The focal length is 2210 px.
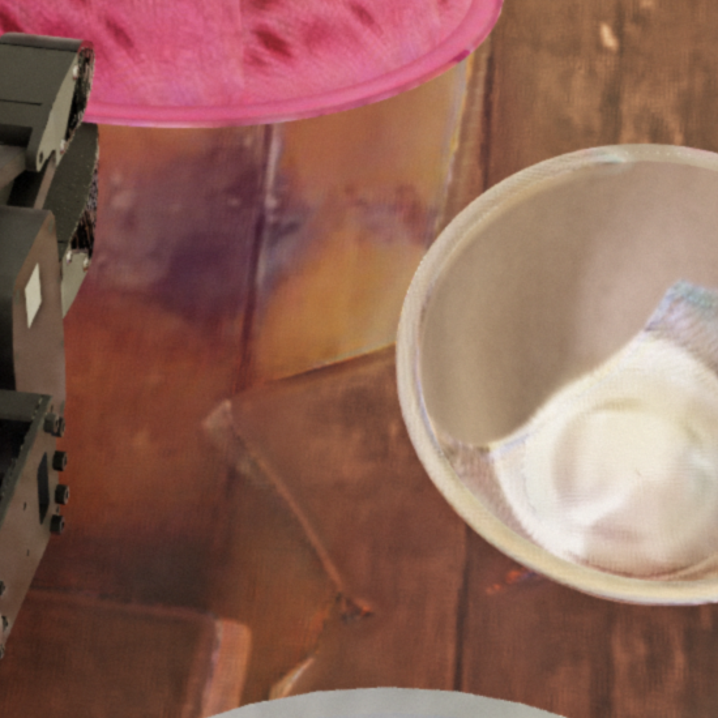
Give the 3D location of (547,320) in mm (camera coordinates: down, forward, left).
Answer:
(-15, 839, -72)

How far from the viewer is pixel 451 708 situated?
0.64 meters

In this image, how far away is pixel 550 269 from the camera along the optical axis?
0.83 meters

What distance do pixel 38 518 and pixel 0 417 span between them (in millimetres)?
30

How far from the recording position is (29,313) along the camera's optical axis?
0.62 m

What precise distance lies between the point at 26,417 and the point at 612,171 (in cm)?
29.3

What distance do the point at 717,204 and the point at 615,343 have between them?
0.07 meters

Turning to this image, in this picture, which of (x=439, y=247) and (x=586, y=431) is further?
(x=586, y=431)

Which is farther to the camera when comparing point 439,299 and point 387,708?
point 439,299

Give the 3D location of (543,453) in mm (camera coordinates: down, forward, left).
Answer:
(36, 837, -70)

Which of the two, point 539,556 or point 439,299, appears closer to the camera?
point 539,556

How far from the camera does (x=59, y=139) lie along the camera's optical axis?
69.0 centimetres

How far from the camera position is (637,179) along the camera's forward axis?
80.8 centimetres

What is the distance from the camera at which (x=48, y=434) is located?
59.7cm

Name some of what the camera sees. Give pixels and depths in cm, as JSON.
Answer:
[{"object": "steel bowl", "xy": [586, 381], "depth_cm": 85.1}]

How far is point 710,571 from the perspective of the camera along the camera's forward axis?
2.633ft

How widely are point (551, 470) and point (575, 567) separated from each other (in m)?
0.11

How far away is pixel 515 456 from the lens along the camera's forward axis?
83.2cm
